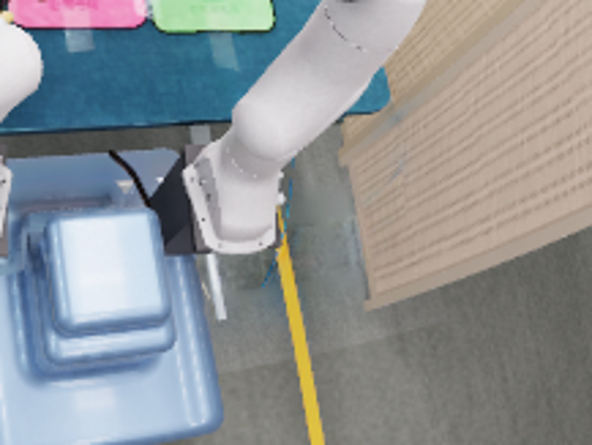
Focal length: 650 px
| the surface at (x=429, y=91) depth (from camera) (centimeters) | 179 |
| the surface at (x=506, y=197) depth (centimeters) | 155 |
| sensor-to-surface at (x=249, y=206) distance (centimeters) | 112 |
| further back: the surface at (x=140, y=217) or the surface at (x=170, y=4) | surface at (x=170, y=4) |
| the surface at (x=88, y=69) range from camera (centimeters) | 117 |
| the surface at (x=249, y=206)–the surface at (x=170, y=4) distance (centimeters) | 49 |
| the surface at (x=211, y=154) camera depth (centimeters) | 111 |
| the surface at (x=506, y=197) ↔ the surface at (x=140, y=217) distance (centimeters) | 91 |
